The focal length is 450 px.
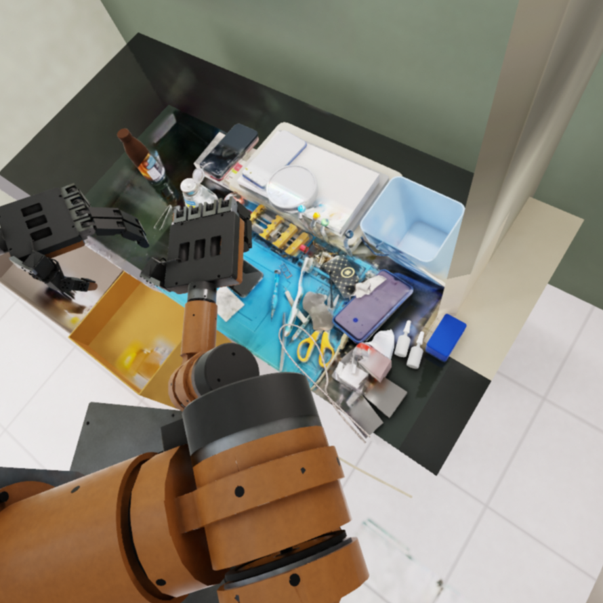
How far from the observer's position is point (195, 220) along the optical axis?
30.35 inches

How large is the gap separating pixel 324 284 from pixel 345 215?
0.515 ft

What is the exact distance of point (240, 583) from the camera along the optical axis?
0.34 m

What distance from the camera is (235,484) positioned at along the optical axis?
0.35m

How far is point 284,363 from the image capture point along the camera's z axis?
946 millimetres

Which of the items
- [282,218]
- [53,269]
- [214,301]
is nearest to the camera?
[214,301]

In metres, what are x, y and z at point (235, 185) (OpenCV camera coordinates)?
(-0.155, -0.275, 1.078)

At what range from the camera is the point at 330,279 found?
98.5cm

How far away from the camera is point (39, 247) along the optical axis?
83.1 cm

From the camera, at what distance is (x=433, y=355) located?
2.916ft

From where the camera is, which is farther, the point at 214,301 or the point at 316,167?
the point at 316,167

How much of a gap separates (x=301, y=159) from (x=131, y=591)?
86.5cm

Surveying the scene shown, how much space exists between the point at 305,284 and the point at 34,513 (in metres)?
0.68

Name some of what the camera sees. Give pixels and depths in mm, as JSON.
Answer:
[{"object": "black phone", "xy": [236, 147], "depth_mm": 1108}, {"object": "light blue plastic container", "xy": [421, 240], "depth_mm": 985}, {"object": "blue cased mobile phone", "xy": [354, 318], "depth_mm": 927}, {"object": "round grey rimmed mirror", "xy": [304, 186], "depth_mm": 960}, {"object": "small blue box", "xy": [446, 343], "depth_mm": 853}]

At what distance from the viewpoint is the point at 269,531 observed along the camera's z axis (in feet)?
1.11

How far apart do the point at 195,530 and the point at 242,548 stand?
0.232ft

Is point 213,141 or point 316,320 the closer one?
point 316,320

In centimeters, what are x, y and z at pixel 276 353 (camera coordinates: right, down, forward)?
(-5.3, 10.8, 95.8)
